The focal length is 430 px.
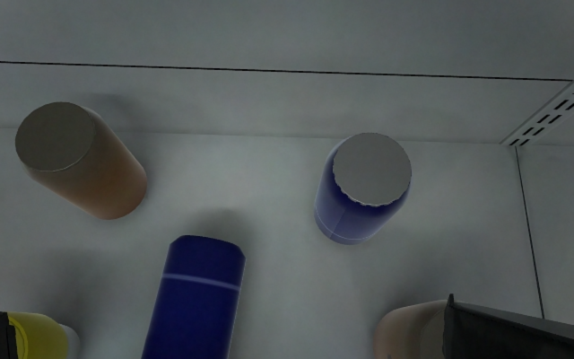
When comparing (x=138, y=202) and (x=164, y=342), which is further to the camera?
(x=138, y=202)

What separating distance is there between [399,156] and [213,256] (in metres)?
0.16

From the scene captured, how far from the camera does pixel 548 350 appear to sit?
0.191 feet

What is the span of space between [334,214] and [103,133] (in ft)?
0.59

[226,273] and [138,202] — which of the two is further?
[138,202]

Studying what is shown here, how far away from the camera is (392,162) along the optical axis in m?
0.30

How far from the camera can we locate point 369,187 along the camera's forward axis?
29.2 centimetres

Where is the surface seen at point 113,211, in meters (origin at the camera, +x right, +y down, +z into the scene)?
(-0.151, 0.028, 0.376)

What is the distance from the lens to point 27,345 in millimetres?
280

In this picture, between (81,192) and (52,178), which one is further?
(81,192)

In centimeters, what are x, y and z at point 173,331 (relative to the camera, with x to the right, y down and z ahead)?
(-8.2, 10.9, 31.1)

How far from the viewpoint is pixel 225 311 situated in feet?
1.07

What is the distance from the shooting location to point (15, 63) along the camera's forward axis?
32.6 cm

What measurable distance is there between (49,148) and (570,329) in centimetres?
31.5

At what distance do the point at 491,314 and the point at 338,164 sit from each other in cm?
22.5

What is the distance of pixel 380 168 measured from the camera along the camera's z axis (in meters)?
0.30

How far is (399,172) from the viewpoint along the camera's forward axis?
296mm
